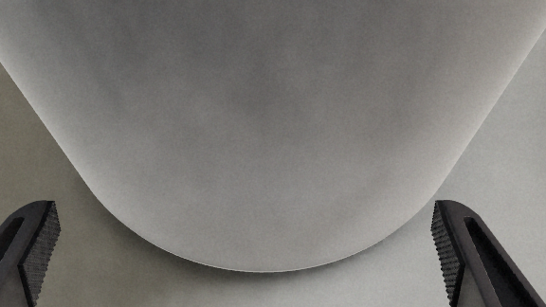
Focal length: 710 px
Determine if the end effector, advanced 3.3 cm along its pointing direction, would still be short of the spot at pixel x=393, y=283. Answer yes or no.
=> yes
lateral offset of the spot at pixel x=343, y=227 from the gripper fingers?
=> right by 3.2 cm
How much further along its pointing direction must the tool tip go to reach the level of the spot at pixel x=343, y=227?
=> 5.5 cm
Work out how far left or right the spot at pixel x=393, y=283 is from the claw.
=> right by 5.7 cm
